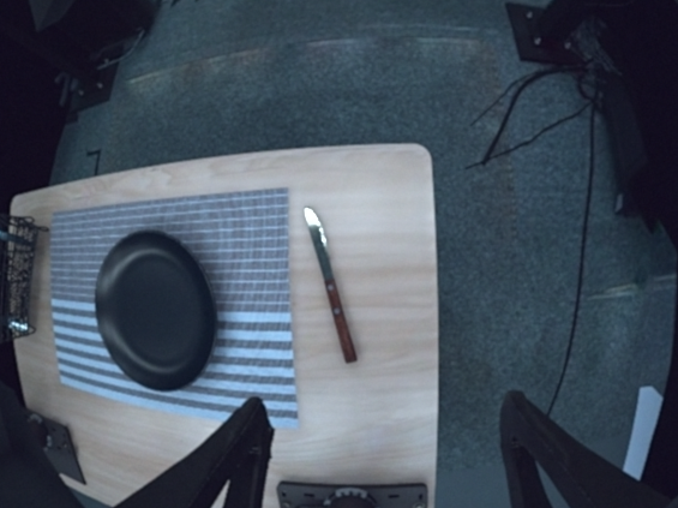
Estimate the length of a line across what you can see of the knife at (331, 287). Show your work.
Actual span ≈ 18.4 cm
Opposite edges: (309, 207), (352, 362)
Span in the image = √((352 − 309)² + (362 − 207)²) = 161 px
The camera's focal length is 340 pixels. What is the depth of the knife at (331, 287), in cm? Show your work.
Depth = focal length × actual span / span in the image = 340 × 18.4 / 161 = 38.9 cm
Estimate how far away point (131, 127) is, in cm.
110.2
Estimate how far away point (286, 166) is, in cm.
39.9
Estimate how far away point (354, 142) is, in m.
1.079
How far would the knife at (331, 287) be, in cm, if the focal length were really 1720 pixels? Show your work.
Depth = focal length × actual span / span in the image = 1720 × 18.4 / 161 = 196.6 cm
